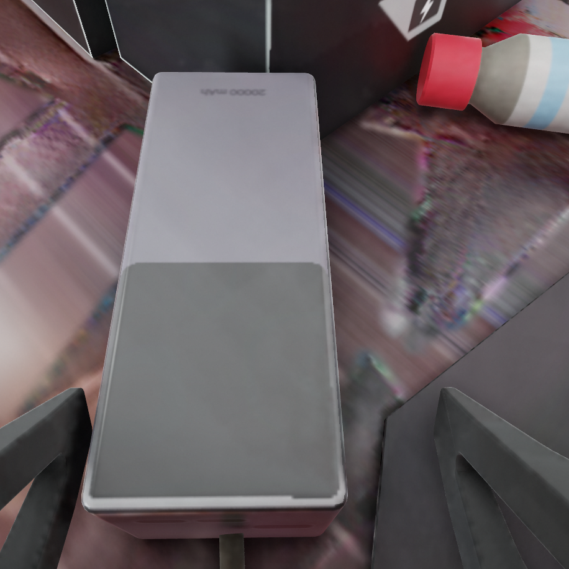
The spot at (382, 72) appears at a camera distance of 219 mm.
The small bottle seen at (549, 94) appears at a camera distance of 201 mm.
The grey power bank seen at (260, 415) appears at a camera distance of 107 mm.
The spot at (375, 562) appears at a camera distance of 136 mm.
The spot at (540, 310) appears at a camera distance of 176 mm.
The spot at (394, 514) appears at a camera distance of 142 mm.
